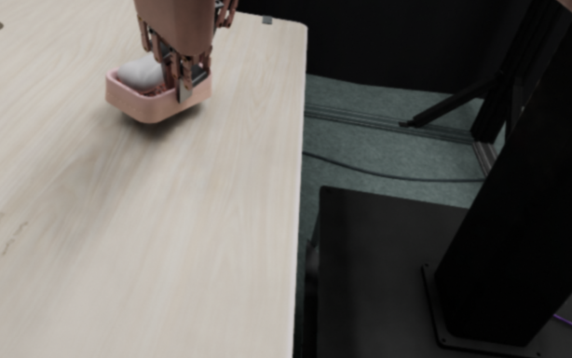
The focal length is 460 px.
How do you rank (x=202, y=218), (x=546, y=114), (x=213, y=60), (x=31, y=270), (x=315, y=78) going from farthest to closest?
(x=315, y=78)
(x=213, y=60)
(x=546, y=114)
(x=202, y=218)
(x=31, y=270)

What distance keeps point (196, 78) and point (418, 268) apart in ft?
1.940

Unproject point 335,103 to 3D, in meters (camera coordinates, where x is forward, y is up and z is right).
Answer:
(1.992, 0.329, 0.216)

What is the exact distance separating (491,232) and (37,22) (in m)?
0.791

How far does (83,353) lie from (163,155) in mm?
254

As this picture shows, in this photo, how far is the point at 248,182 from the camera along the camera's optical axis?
0.530m

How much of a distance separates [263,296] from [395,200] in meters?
0.671

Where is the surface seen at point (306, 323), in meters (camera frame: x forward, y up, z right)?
(0.946, -0.295, 0.041)

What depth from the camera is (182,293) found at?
401 millimetres

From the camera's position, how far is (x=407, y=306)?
80.6 cm

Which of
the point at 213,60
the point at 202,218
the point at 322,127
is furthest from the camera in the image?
the point at 322,127

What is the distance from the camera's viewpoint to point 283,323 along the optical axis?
1.293 ft

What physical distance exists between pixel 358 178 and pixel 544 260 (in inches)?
38.57

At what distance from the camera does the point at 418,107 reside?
81.73 inches

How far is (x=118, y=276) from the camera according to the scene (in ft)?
1.328

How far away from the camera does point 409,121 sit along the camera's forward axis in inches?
73.88

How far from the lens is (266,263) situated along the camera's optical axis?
17.39 inches

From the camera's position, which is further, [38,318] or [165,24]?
[165,24]

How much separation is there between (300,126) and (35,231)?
0.351 m

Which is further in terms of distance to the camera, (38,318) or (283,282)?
(283,282)

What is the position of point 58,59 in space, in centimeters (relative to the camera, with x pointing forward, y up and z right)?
(68.0, 17.7, -33.7)

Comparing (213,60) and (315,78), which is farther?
(315,78)

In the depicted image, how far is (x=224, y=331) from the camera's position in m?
0.379
